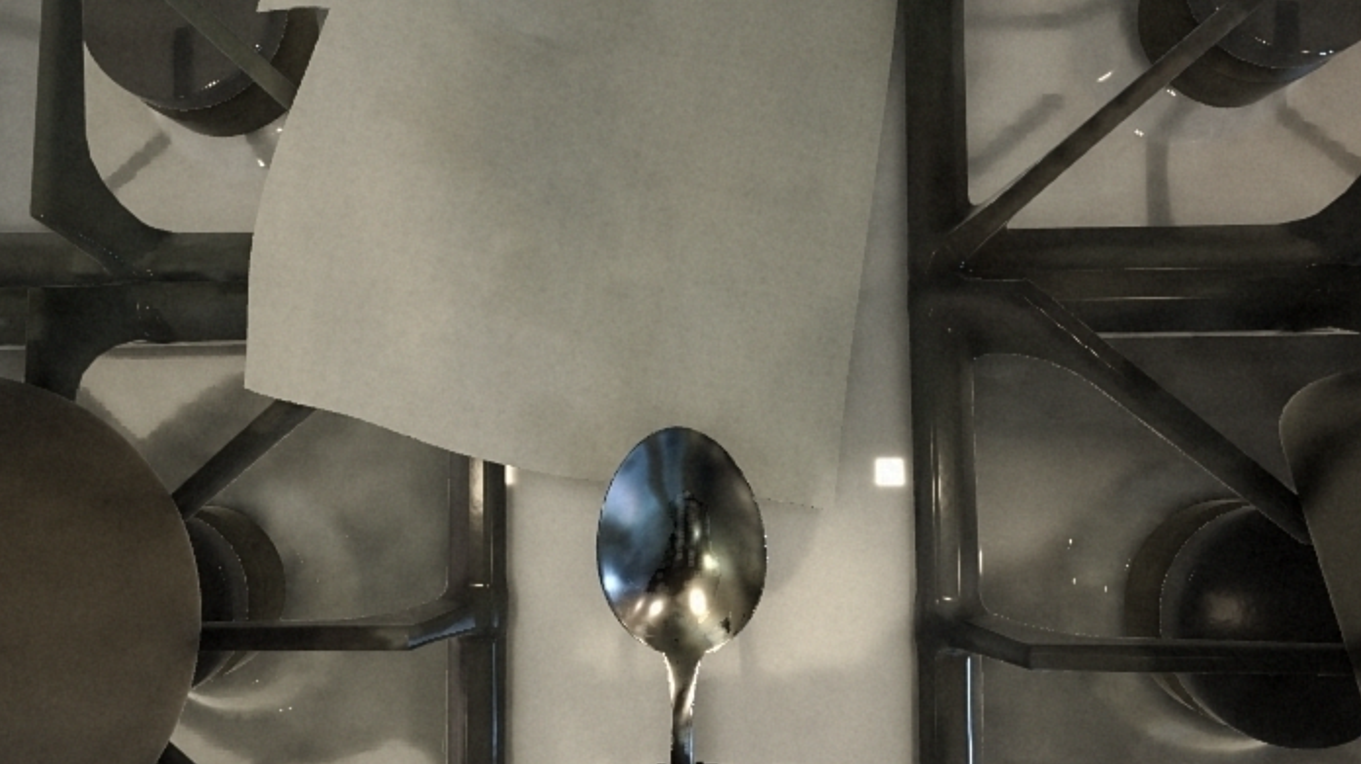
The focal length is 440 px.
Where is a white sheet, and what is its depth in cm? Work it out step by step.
Location: (605, 184)
Edges: (319, 35), (883, 106)
Span in pixels = sqrt((883 - 319)**2 + (106 - 35)**2) = 568 px
Actual span ~ 18.0 cm
Depth = focal length * actual span / span in pixels = 440 * 18.0 / 568 = 13.9 cm
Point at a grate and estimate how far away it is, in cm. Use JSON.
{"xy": [961, 237], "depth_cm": 13.9}
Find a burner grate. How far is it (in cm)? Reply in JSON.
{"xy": [963, 323], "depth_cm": 14.4}
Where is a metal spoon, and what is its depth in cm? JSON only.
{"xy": [658, 532], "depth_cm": 11.7}
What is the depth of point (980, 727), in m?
0.14
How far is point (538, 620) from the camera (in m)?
0.15
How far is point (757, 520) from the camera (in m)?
0.10
